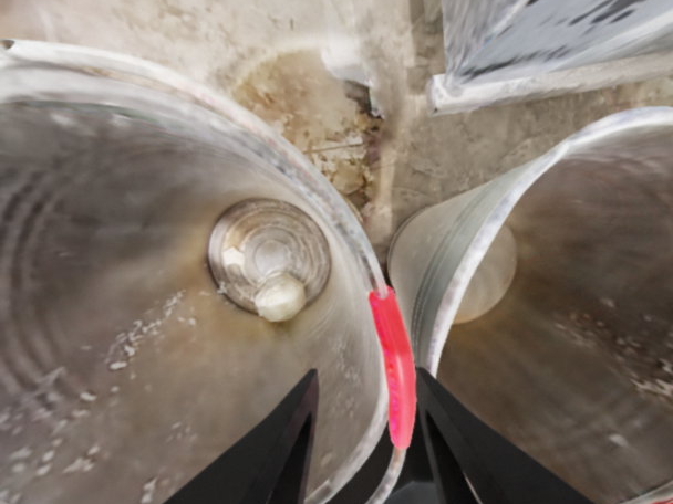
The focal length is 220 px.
<question>How far must the arm move sideways so the gripper is aligned with pixel (395, 175)?</question>
<answer>Right: 65 millimeters</answer>
<question>In this wrist-cam shot, is pixel (7, 369) on the left or the right side of the fingers?</question>
<answer>Left</answer>
<question>How far forward, along the gripper's axis, is pixel (197, 260) from the tips of the jaws?</question>
<answer>287 millimeters</answer>
